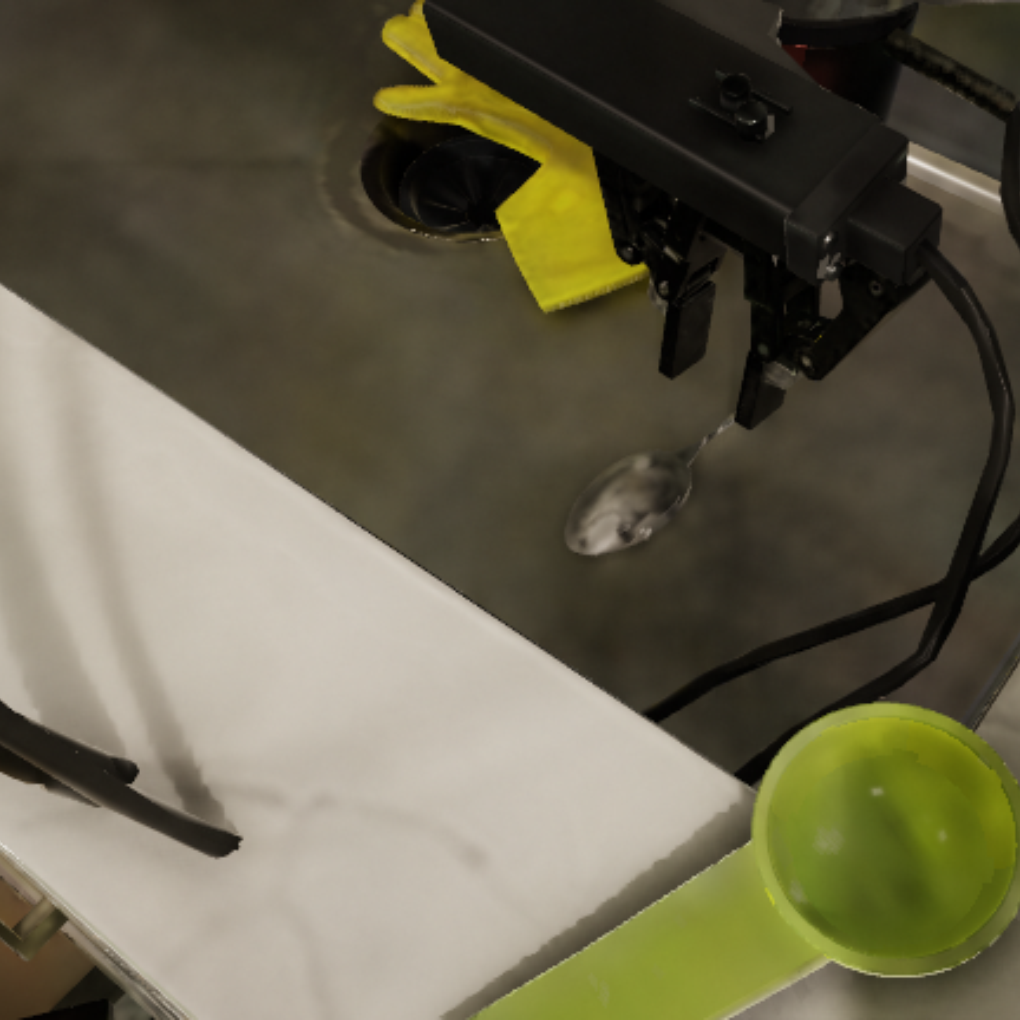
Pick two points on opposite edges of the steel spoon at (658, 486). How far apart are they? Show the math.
Real size ≈ 3.0 cm
Endpoints: (631, 455), (678, 509)
Apparent size = √((678 − 631)² + (509 − 455)²) = 72 px
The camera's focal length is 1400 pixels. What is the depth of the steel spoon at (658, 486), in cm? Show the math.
Distance = focal length × real size / apparent size = 1400 × 3.0 / 72 = 58.3 cm
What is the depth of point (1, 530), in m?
0.268
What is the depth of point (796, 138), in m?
0.348
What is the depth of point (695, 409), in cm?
58.0
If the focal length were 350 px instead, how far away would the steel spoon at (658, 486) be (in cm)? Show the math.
Distance = focal length × real size / apparent size = 350 × 3.0 / 72 = 14.6 cm
